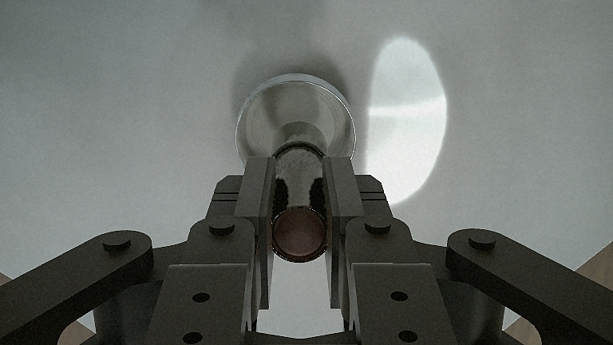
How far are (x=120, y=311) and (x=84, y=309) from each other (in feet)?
0.036

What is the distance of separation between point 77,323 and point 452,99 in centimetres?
16.7

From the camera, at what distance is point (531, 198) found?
0.214 m

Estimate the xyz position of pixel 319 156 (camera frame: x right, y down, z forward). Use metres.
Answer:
(0.004, -0.005, 0.176)

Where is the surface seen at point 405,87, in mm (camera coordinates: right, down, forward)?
(33, -28, 205)

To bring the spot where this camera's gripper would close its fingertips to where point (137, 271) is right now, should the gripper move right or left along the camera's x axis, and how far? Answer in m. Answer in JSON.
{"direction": "left", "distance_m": 0.028}

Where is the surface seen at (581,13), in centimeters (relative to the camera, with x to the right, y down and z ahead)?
(8.3, -4.8, 18.8)

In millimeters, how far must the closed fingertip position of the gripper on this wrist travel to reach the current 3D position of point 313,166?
13

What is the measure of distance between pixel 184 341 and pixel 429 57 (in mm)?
147

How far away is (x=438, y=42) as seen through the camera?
199 millimetres

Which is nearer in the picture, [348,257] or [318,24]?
[348,257]

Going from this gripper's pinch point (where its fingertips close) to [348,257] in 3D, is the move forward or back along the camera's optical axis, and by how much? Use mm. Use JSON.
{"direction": "back", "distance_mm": 48}

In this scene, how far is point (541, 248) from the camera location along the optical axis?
0.218 metres

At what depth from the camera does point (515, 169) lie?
0.696ft

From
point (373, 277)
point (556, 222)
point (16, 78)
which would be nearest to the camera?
point (373, 277)

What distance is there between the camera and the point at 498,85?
0.203m

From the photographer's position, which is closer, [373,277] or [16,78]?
[373,277]

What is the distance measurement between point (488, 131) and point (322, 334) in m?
0.097

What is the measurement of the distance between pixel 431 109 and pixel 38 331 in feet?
0.489

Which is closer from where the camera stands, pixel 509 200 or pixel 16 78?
pixel 16 78

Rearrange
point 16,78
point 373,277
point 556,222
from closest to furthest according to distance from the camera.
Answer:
point 373,277 < point 16,78 < point 556,222

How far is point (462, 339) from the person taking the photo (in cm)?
11.3

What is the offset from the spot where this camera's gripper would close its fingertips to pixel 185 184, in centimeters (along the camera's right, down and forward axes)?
(-4.1, -0.3, 6.2)

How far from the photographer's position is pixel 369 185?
148mm

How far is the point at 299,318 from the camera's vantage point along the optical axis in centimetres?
23.4

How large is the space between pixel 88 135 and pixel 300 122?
0.237ft

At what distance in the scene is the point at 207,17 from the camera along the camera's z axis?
19.5 centimetres
